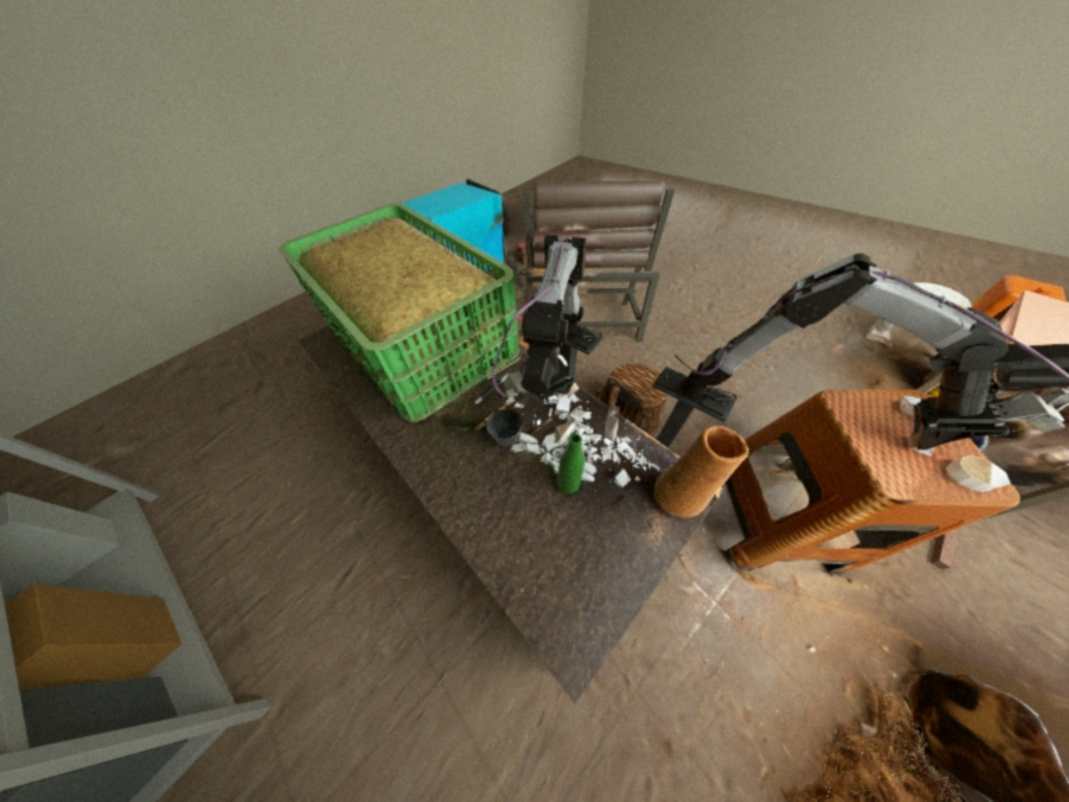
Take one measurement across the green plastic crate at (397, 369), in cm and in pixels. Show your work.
True size ≈ 52.9 cm
Edges: (339, 340), (478, 247)
Size in pixels = √((478 − 339)² + (340 − 247)²) = 167 px
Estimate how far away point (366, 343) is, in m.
0.69
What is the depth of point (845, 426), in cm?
73.1
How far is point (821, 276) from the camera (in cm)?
63.1
